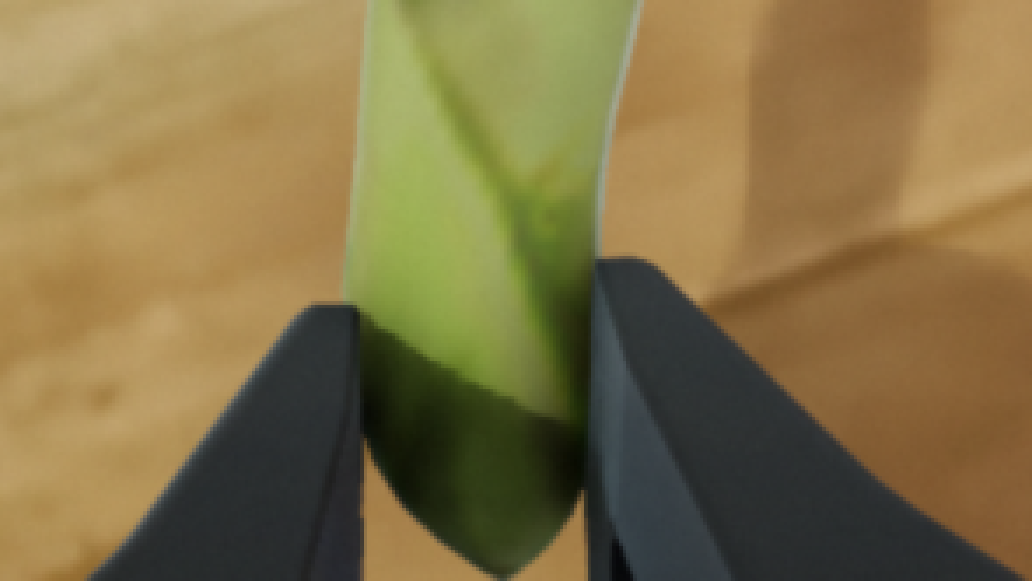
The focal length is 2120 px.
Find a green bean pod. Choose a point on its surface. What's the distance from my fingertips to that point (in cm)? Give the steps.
Where the fingertips would meet: at (473, 375), depth ≈ 11.4 cm
Green bean pod: at (453, 313), depth ≈ 10.7 cm
Ahead = object depth - fingertip depth = 10.7 - 11.4 = -0.7 cm
Right of the fingertips ≈ -0.1 cm
Down from the fingertips ≈ -0.4 cm
Distance = √(ahead² + right² + down²) = √((-0.7)² + (-0.1)² + (-0.4)²) = 0.8 cm
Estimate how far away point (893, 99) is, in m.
0.173
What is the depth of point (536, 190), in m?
0.107
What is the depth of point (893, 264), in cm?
17.7
